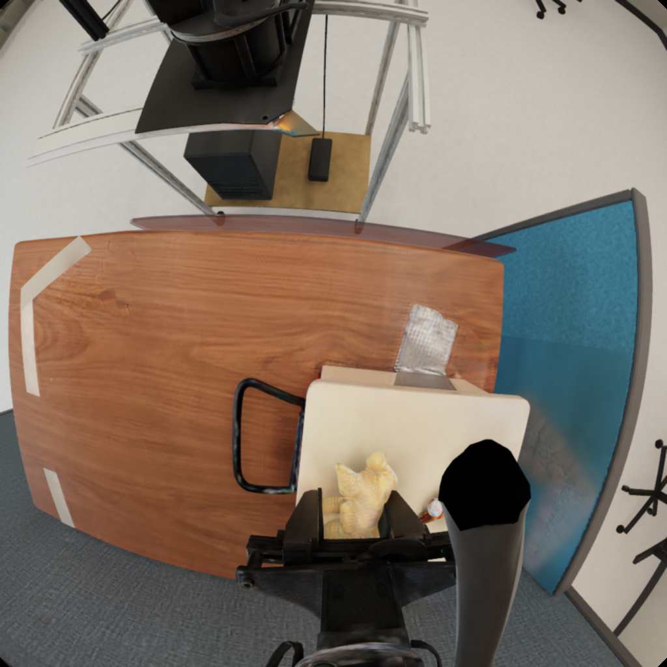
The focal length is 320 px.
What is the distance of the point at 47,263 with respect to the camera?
0.883 feet

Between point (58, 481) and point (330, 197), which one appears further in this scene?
point (330, 197)

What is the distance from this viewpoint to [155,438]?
28.4 cm

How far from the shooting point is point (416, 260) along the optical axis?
0.28 meters

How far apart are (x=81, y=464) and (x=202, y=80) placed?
17.58 inches

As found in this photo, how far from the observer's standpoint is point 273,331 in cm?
28.0

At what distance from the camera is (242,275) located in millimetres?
276

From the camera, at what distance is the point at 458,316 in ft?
0.93

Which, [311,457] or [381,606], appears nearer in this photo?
[381,606]

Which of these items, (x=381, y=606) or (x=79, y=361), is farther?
(x=79, y=361)

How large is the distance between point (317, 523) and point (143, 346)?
0.24 metres

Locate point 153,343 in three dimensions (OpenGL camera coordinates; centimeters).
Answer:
(-17.5, -1.0, -27.8)

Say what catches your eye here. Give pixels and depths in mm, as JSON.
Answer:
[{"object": "black drawer handle", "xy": [238, 422], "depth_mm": 239}]

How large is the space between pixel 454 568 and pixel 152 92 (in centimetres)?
44.8

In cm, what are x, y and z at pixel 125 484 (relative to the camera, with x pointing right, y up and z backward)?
(-24.0, -17.5, -28.7)

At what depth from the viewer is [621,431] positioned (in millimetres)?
227

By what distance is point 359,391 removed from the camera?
0.18m

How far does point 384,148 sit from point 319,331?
0.37 meters
